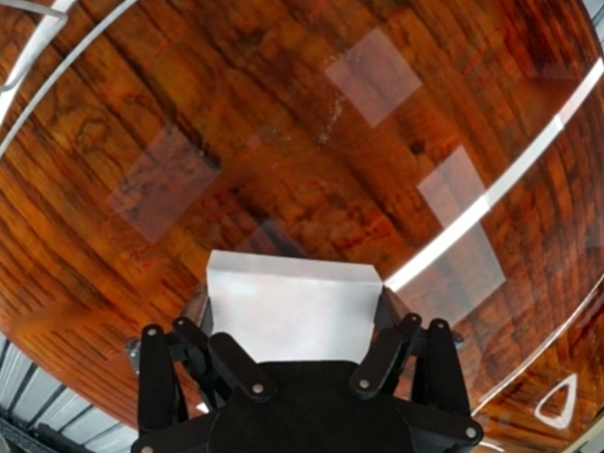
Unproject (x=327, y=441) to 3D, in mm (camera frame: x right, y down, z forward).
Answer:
(8, 56, 67)

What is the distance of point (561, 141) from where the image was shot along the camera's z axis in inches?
6.95

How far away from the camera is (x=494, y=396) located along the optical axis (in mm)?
293

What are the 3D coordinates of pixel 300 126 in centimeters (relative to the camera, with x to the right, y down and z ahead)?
(0.0, -5.3, 15.7)

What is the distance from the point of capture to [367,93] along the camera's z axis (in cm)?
15.4

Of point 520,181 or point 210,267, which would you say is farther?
point 520,181

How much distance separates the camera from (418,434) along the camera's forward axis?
0.073 metres

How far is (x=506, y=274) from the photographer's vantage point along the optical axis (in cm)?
21.7

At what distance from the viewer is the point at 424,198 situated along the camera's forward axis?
0.182m

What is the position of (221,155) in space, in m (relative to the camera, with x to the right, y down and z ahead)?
(-0.043, -0.038, 0.158)

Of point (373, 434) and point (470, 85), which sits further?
point (470, 85)

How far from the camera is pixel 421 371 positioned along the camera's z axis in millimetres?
128

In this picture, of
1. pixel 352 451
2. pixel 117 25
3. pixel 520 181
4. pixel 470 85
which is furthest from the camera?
pixel 520 181

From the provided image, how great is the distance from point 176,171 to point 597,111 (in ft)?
1.115

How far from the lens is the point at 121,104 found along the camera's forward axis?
0.139 meters

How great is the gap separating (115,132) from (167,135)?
3.2 cm

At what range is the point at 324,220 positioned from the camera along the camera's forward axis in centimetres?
18.0

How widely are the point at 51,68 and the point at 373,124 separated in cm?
19.4

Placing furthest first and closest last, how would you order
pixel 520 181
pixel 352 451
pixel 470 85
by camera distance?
1. pixel 520 181
2. pixel 470 85
3. pixel 352 451

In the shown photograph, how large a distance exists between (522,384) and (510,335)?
0.113 metres

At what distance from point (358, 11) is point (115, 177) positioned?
0.543 ft

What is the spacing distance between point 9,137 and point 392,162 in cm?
23.3

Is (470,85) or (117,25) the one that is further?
(470,85)
